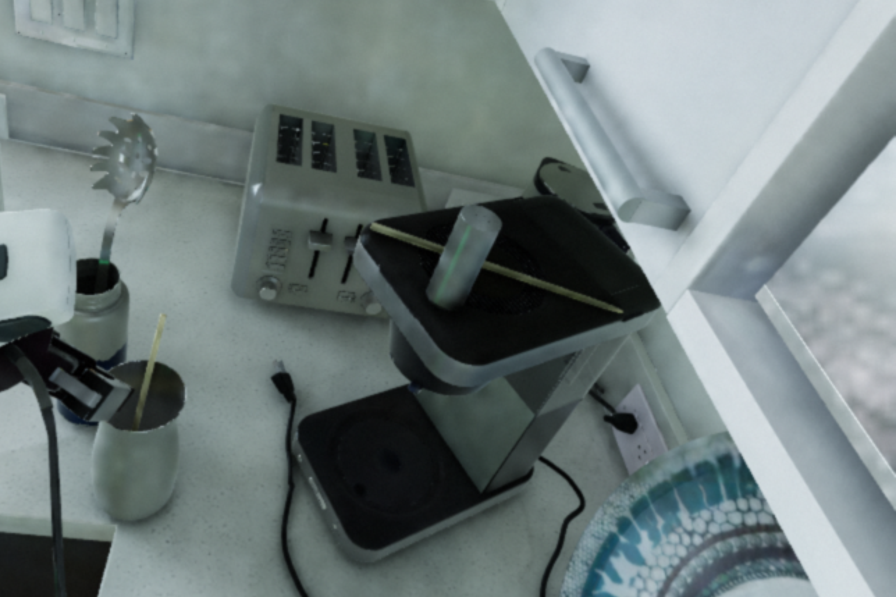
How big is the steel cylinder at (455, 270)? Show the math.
Actual size ≈ 8.7 cm
Edges: (438, 307), (485, 208)
Size in pixels = √((485 - 438)² + (307 - 208)²) = 110 px
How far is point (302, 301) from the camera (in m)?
0.941
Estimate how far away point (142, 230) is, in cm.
100.8
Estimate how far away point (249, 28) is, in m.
0.999
